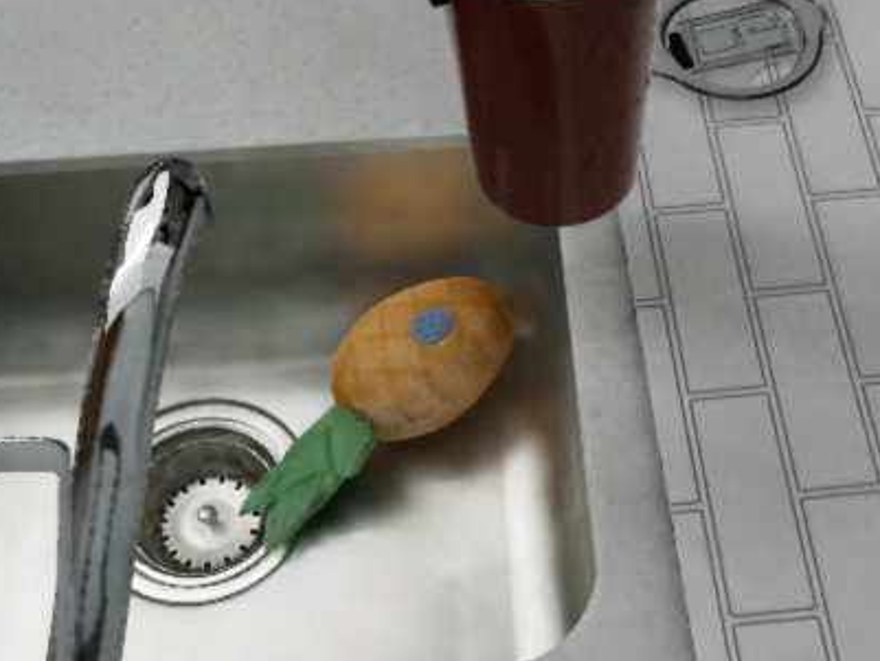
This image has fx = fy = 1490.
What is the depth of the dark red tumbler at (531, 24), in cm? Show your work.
Real span ≈ 8.0 cm
Edge pixels: (441, 13), (655, 40)
Apparent span = √((655 − 441)² + (40 − 13)²) = 216 px
Distance = focal length × real span / apparent span = 1490 × 8.0 / 216 = 55.2 cm
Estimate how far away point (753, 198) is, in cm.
69.0
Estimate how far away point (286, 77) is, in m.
0.747
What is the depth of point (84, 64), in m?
0.754
